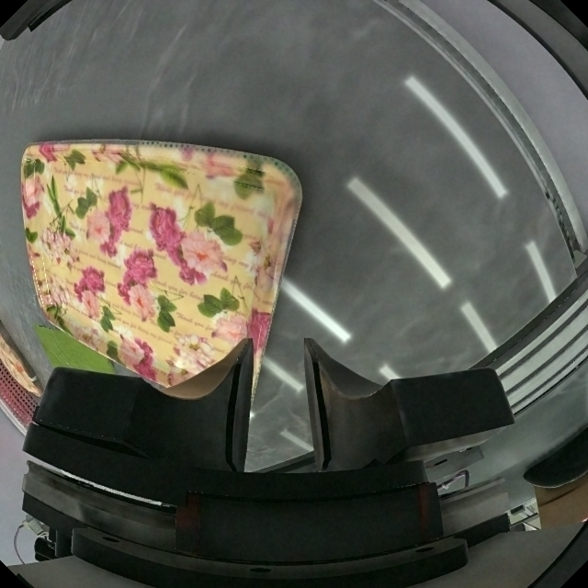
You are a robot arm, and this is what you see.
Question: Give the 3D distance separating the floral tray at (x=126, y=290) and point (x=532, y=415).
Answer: ~17.1 inches

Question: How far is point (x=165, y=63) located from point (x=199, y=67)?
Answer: ~1.2 inches

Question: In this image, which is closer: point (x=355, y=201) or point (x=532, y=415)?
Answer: point (x=355, y=201)

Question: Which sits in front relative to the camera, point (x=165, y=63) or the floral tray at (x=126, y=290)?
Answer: point (x=165, y=63)

